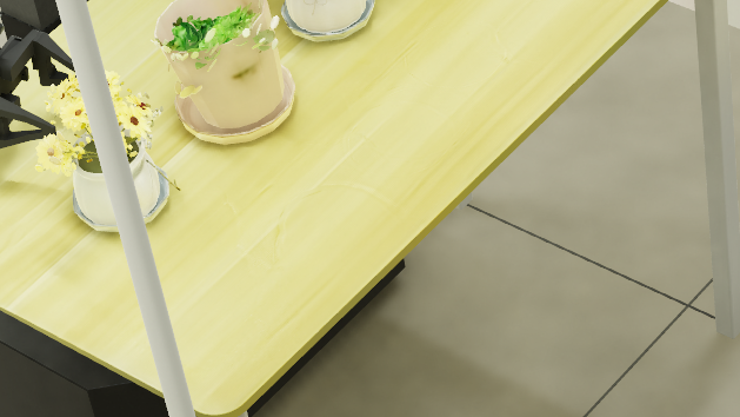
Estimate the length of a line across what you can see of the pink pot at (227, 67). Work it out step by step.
True size: about 12.1 cm
Opposite edges: (178, 77), (274, 31)
Size in pixels = sqrt((274 - 178)^2 + (77 - 31)^2) = 106 px
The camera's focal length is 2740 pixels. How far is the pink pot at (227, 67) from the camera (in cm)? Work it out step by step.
Depth = focal length * true size / size in pixels = 2740 * 12.1 / 106 = 312.8 cm
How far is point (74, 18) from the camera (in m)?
2.217
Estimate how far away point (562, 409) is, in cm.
370.9
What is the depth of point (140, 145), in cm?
297.9
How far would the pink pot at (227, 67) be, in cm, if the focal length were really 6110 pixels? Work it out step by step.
Depth = focal length * true size / size in pixels = 6110 * 12.1 / 106 = 697.5 cm
